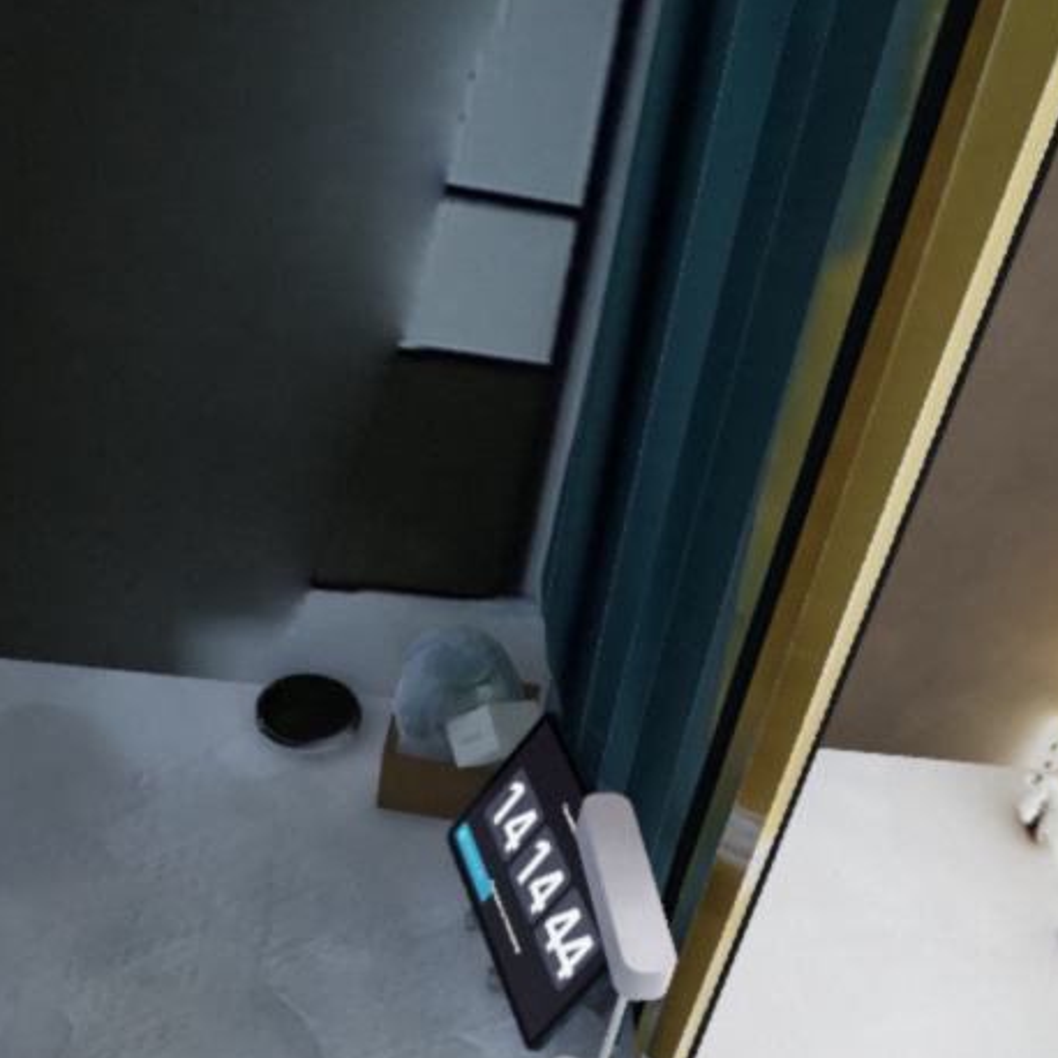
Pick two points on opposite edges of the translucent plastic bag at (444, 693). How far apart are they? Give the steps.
Actual size ~ 13.4 cm
Edge pixels: (399, 736), (500, 642)
Apparent size = sqrt((500 - 399)**2 + (736 - 642)**2) = 138 px
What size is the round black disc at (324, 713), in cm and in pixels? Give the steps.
Actual size ~ 10.2 cm
Edge pixels: (256, 713), (362, 713)
Apparent size = 362 - 256 = 106 px
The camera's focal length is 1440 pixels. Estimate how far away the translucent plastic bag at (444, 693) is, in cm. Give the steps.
Distance from the camera = focal length * actual size / apparent size = 1440 * 13.4 / 138 = 139.8 cm
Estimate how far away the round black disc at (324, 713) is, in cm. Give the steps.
Distance from the camera = focal length * actual size / apparent size = 1440 * 10.2 / 106 = 138.6 cm
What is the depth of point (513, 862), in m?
1.25
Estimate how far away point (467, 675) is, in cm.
128.5
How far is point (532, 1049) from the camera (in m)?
1.18
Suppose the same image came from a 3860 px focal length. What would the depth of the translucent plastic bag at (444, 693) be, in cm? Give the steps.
Distance from the camera = focal length * actual size / apparent size = 3860 * 13.4 / 138 = 374.8 cm
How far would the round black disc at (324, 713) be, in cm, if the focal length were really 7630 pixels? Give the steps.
Distance from the camera = focal length * actual size / apparent size = 7630 * 10.2 / 106 = 734.2 cm
